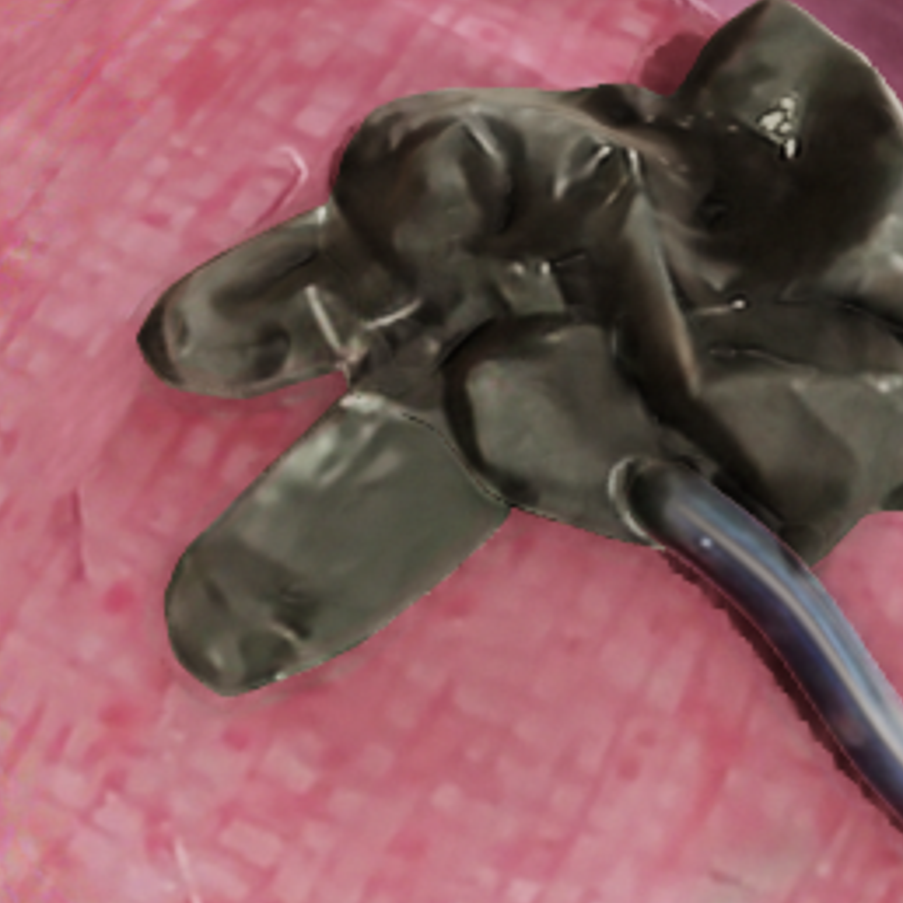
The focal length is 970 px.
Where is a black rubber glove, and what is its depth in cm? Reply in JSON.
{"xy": [785, 327], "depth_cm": 13.5}
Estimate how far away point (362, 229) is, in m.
0.162
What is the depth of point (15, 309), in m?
0.169
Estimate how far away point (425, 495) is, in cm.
15.3
